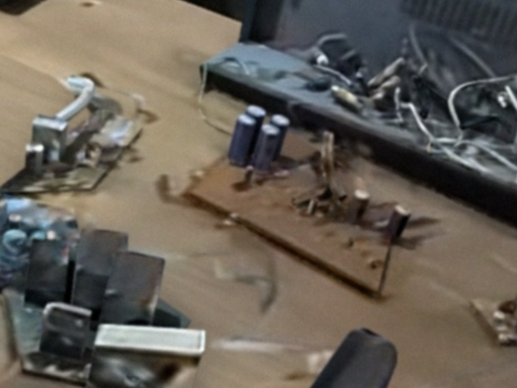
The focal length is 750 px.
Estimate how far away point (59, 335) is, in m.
0.353
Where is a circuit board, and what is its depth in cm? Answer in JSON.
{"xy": [115, 290], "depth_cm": 35.1}
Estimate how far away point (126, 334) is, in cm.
33.8
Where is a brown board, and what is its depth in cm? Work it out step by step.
Pixel: (351, 229)
Edges: (229, 147), (399, 236)
Size in pixels = sqrt((399 - 229)^2 + (236 - 147)^2) = 192 px
True size: about 13.2 cm
Depth = focal length * true size / size in pixels = 750 * 13.2 / 192 = 51.6 cm
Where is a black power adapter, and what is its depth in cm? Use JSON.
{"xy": [353, 387], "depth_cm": 28.8}
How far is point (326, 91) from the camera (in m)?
0.618
